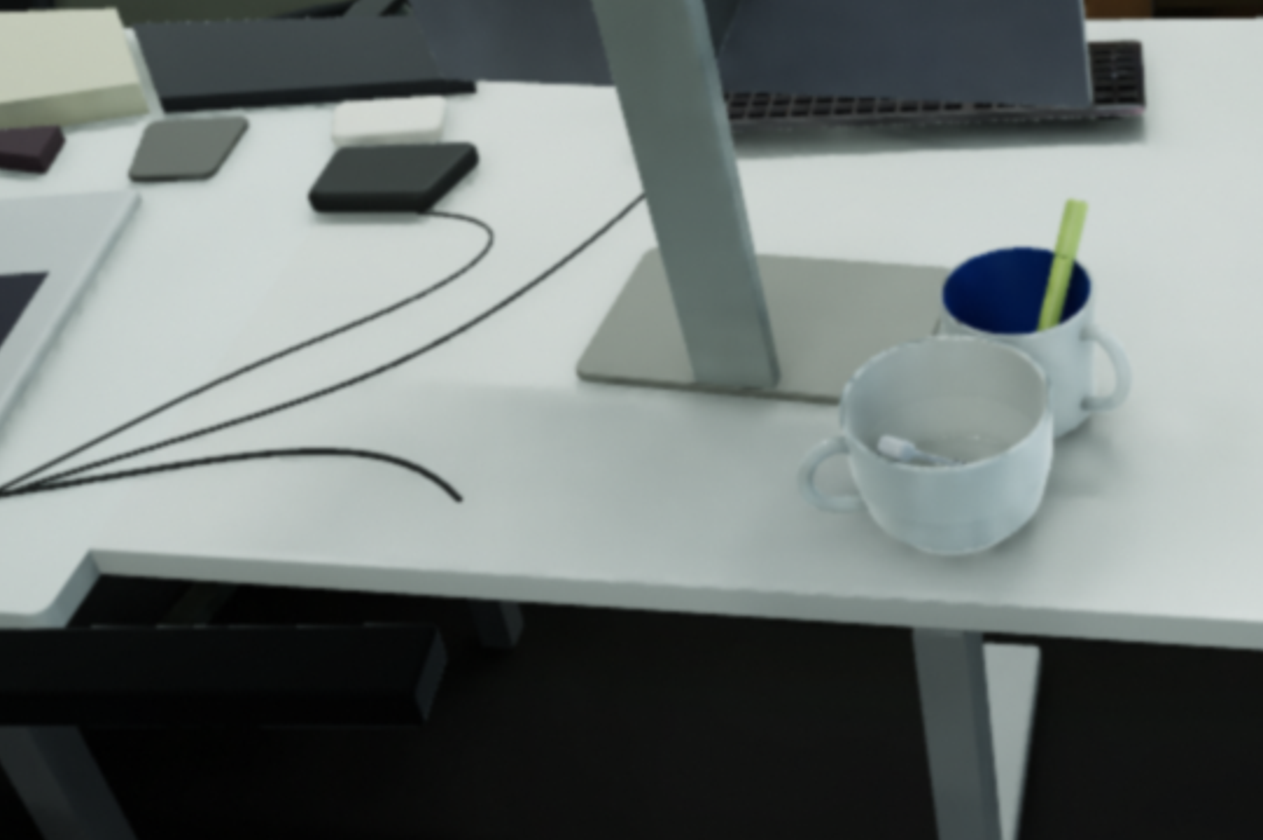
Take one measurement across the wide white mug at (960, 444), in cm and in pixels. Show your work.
True size ~ 13.8 cm
Endpoints: (840, 399), (1045, 477)
Apparent size = sqrt((1045 - 840)**2 + (477 - 399)**2) = 219 px
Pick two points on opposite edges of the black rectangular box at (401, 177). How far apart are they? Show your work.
True size ~ 12.9 cm
Endpoints: (320, 177), (466, 177)
Apparent size = 466 - 320 = 146 px
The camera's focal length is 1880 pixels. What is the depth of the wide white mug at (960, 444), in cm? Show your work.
Depth = focal length * true size / apparent size = 1880 * 13.8 / 219 = 118.5 cm
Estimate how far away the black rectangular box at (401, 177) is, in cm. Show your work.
Depth = focal length * true size / apparent size = 1880 * 12.9 / 146 = 166.1 cm
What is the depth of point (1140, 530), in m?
1.21
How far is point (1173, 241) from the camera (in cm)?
145.5
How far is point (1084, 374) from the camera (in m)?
1.27
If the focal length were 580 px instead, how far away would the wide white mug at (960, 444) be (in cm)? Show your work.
Depth = focal length * true size / apparent size = 580 * 13.8 / 219 = 36.5 cm
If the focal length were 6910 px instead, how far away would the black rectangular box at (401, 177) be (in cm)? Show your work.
Depth = focal length * true size / apparent size = 6910 * 12.9 / 146 = 610.5 cm
